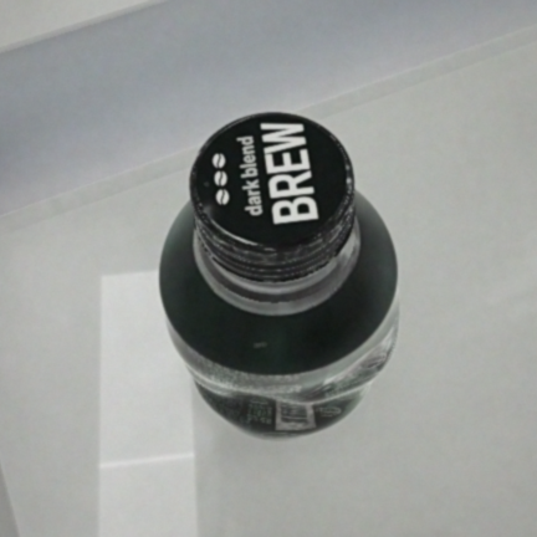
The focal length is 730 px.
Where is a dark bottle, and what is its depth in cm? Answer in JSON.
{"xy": [262, 369], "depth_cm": 18.8}
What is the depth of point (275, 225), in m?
0.157
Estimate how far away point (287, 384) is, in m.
0.199
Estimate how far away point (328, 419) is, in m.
0.246
